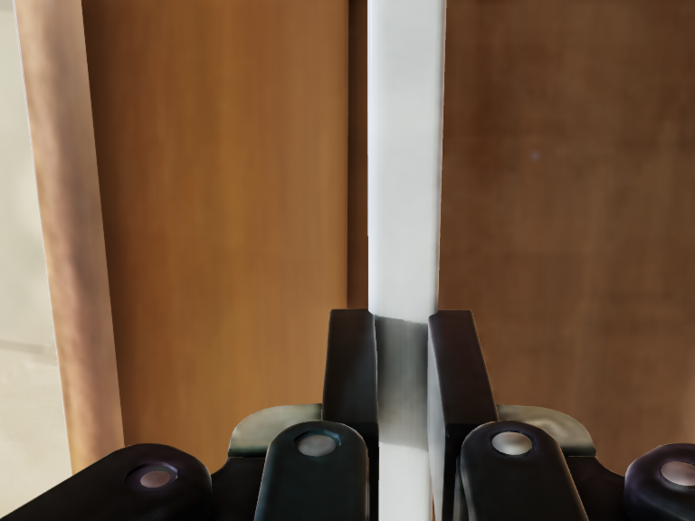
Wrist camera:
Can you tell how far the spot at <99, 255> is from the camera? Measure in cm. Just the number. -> 14.6
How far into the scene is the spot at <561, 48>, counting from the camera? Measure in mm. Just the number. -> 275
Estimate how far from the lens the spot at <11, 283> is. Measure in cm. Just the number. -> 86.5
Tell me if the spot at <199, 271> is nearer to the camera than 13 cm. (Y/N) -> N
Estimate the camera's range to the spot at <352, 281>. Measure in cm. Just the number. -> 31.9
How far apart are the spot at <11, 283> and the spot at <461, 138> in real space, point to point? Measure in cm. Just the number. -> 66.8
